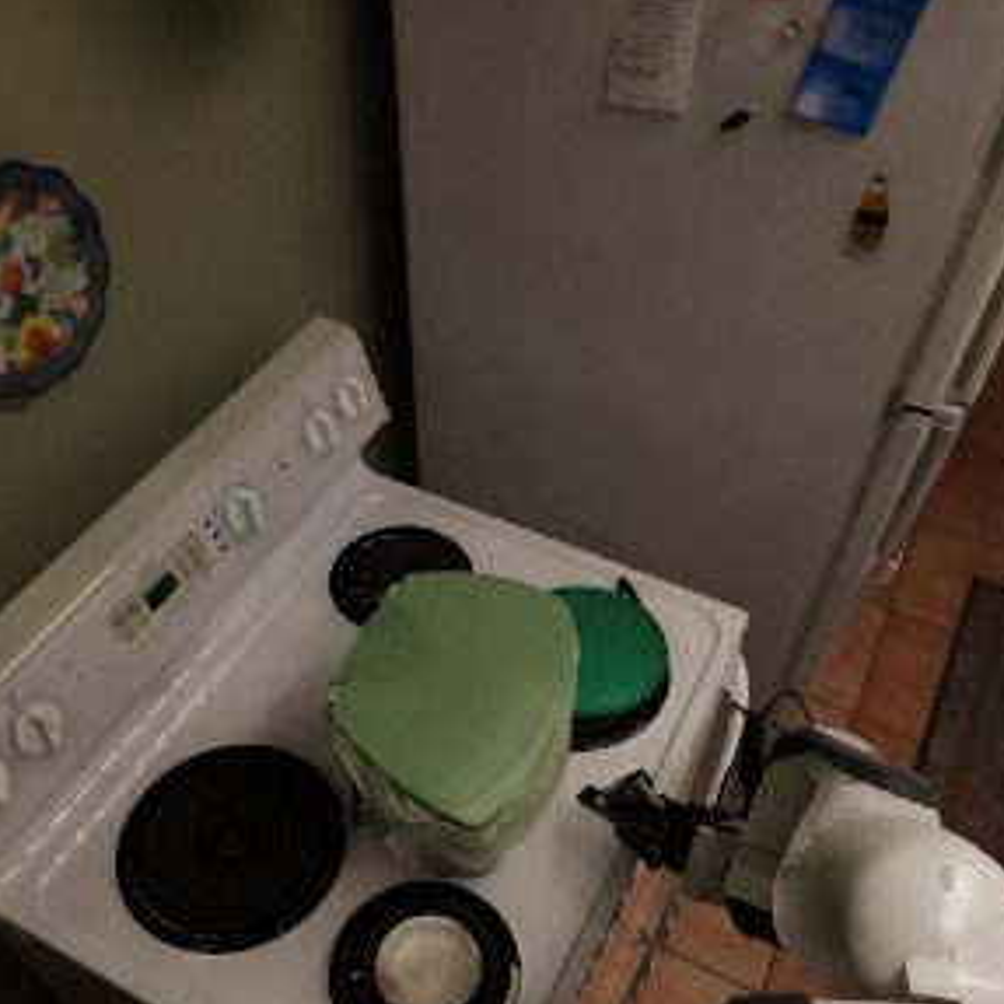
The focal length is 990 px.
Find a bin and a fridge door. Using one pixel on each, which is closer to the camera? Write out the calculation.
Bin: at (491, 662), depth ≈ 95.3 cm
Fridge door: at (883, 474), depth ≈ 130.1 cm
Compare the depths: 95.3 < 130.1
Closer: bin
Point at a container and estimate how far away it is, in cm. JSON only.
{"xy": [474, 844], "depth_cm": 89.2}
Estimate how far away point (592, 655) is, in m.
1.20
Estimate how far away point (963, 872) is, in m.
0.46
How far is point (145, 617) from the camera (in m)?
1.05
